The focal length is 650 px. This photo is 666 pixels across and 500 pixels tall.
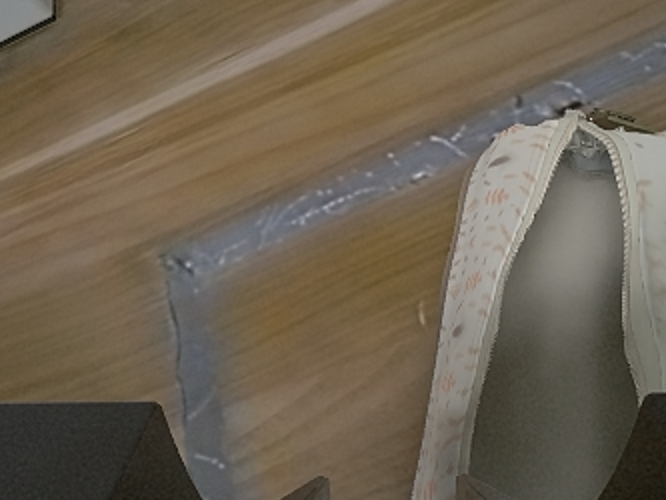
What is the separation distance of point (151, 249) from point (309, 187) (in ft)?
0.273

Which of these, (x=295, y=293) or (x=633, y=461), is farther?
(x=295, y=293)

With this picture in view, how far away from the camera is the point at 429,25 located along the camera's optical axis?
0.305 metres

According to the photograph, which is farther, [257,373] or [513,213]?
[257,373]

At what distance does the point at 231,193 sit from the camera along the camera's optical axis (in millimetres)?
311

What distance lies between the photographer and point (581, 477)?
215mm

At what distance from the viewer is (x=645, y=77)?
25.7 centimetres

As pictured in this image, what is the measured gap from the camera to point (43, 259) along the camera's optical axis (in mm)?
339

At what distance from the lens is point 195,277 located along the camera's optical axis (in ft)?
0.988

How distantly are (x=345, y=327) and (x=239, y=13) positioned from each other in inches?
7.55

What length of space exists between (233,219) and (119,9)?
0.177m

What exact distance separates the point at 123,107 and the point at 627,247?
27.2cm

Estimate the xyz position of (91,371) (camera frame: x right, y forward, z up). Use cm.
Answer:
(-10.9, 30.3, -5.4)

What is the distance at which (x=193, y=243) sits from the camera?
308mm

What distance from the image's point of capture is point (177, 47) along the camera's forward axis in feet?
1.186

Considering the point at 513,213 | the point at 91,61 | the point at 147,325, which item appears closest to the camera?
the point at 513,213

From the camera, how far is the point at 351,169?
0.292m

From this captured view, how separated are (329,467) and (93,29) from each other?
29.5 cm

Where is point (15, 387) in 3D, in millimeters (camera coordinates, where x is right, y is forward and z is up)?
(-148, 315, -63)

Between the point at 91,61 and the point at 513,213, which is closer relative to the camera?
the point at 513,213

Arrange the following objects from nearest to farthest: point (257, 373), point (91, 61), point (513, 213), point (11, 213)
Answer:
point (513, 213), point (257, 373), point (11, 213), point (91, 61)

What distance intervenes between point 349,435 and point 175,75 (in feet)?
0.706

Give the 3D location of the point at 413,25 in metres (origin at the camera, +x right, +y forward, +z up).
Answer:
(0.039, 0.309, 0.108)
